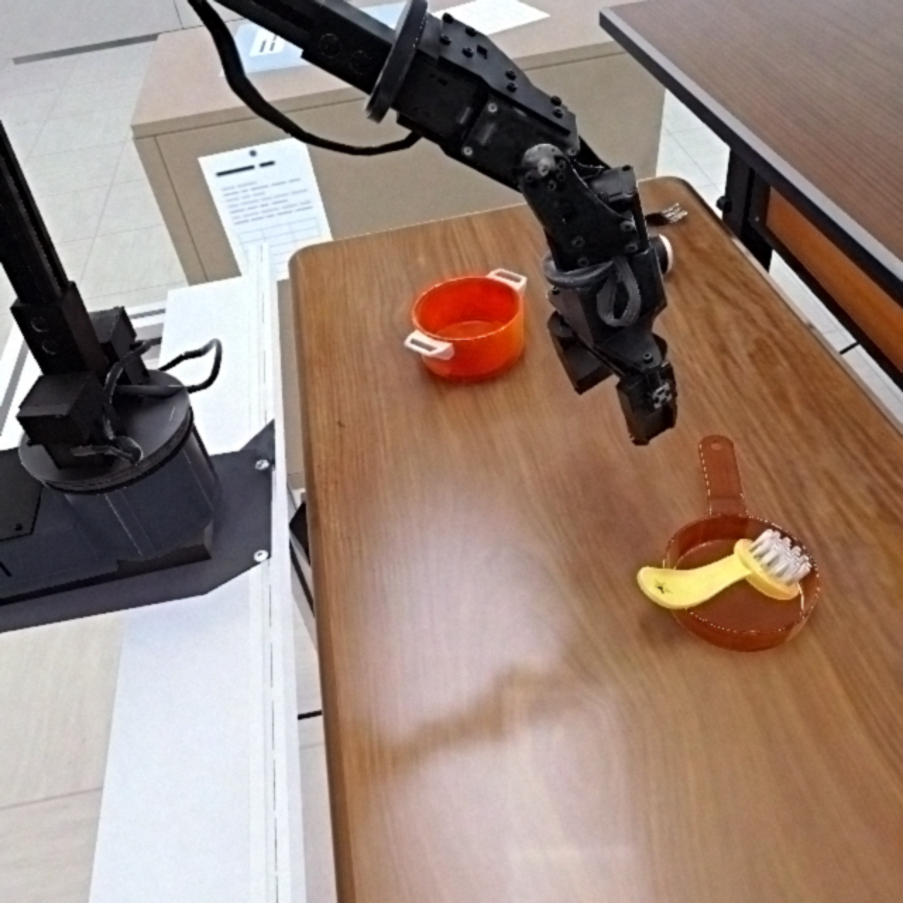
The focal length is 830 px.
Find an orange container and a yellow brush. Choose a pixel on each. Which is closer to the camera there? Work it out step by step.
Orange container: at (477, 333), depth ≈ 68.3 cm
Yellow brush: at (771, 573), depth ≈ 45.1 cm
Depths: 45.1 < 68.3
Closer: yellow brush
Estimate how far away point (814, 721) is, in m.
0.419
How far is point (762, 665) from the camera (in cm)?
44.5
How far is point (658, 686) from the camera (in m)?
0.443
